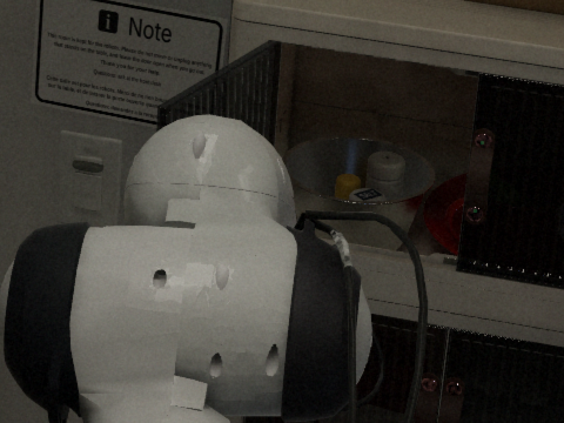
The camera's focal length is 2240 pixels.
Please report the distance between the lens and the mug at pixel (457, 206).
About 7.1 feet
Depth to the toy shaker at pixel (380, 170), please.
About 7.2 feet
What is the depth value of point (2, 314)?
About 4.3 feet
